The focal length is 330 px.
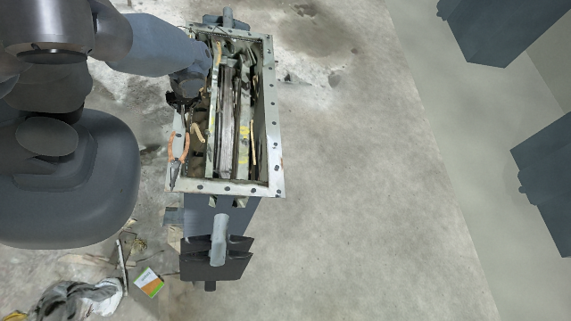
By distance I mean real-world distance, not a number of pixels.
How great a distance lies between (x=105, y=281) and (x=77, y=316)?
14.1 cm

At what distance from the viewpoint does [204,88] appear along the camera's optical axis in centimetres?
127.0

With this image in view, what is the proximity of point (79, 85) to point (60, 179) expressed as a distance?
437 millimetres

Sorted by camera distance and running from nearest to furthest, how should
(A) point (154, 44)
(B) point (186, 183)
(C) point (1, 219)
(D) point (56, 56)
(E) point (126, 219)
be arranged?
1. (D) point (56, 56)
2. (A) point (154, 44)
3. (B) point (186, 183)
4. (C) point (1, 219)
5. (E) point (126, 219)

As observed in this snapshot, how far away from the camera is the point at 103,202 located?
3.952 ft

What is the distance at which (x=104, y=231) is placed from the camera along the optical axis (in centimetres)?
124.9

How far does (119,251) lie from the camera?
136.4 centimetres

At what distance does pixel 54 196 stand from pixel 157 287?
1.673ft

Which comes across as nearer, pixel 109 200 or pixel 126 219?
pixel 109 200

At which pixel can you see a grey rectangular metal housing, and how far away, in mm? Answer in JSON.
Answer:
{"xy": [214, 187], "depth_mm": 930}

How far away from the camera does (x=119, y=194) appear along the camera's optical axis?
1.25 meters

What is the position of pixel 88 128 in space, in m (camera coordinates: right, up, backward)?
(-0.779, 0.125, -1.323)

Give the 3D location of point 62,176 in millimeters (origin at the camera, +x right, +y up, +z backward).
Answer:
(-758, -53, -1133)

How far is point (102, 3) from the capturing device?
0.41m

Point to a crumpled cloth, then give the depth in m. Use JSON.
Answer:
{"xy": [63, 304], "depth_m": 1.196}

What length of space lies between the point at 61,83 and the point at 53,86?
0.055 feet

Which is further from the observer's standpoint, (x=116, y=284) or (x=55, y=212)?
(x=116, y=284)

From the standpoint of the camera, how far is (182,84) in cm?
70.6

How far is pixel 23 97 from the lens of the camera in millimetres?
817

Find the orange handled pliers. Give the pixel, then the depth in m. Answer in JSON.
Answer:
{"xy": [177, 168], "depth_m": 0.913}
